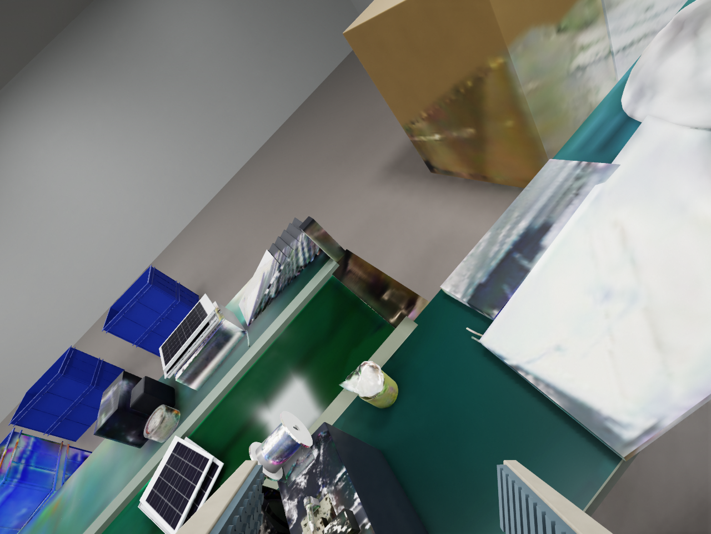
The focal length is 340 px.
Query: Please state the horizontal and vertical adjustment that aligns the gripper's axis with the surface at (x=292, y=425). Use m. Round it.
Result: 0.10 meters left / 0.10 meters down
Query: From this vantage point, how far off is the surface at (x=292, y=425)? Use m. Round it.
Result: 0.52 meters
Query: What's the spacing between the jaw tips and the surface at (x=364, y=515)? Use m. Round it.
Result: 0.39 meters
